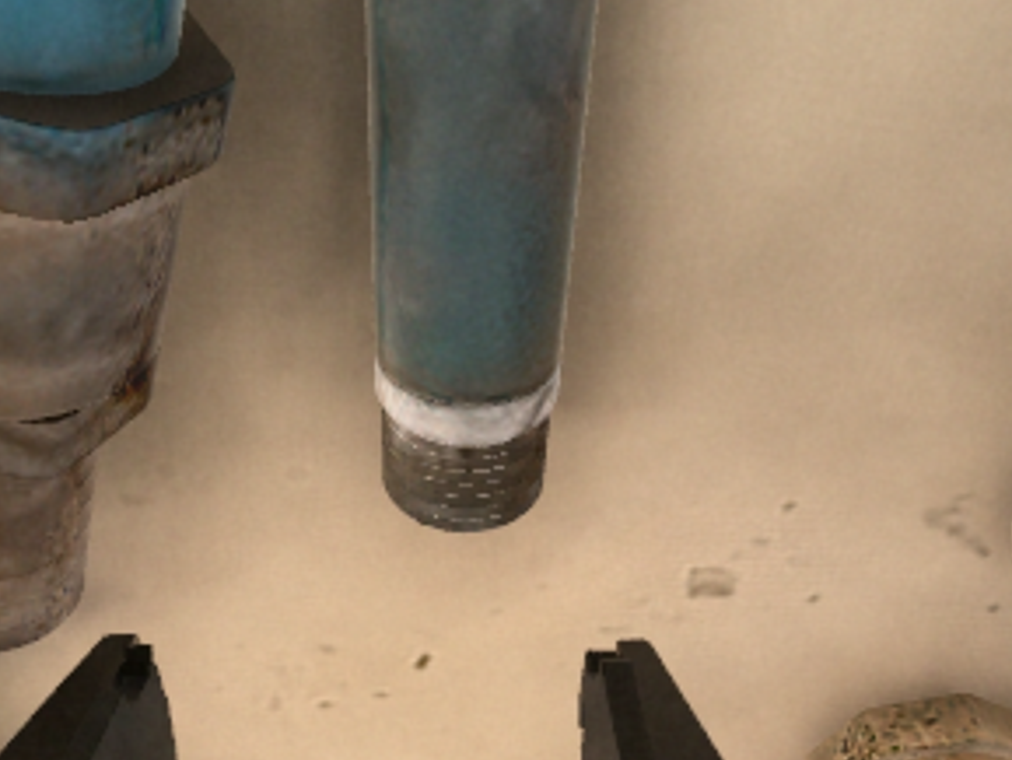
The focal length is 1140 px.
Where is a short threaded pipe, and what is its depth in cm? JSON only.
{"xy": [495, 243], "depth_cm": 10.8}
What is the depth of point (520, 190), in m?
0.105
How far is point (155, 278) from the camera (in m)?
0.107
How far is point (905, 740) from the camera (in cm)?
18.1
